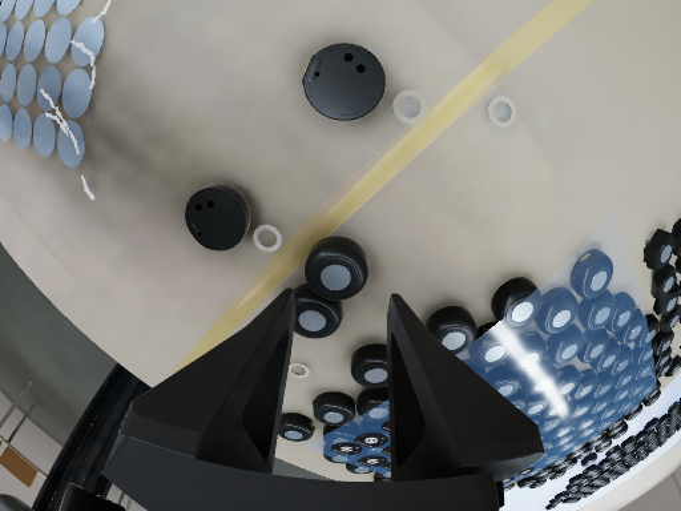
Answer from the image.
Comparing the surface at (313, 398) and the surface at (464, 281), the more distant object is the surface at (313, 398).
Looking at the surface at (623, 198) and the surface at (248, 362), the one further back is the surface at (623, 198).
The range from the camera to the surface at (335, 249) is 0.130 m.
In this image, the depth of the surface at (298, 194) is roughly 0.132 m.
The surface at (234, 210) appears at a camera distance of 0.122 m.
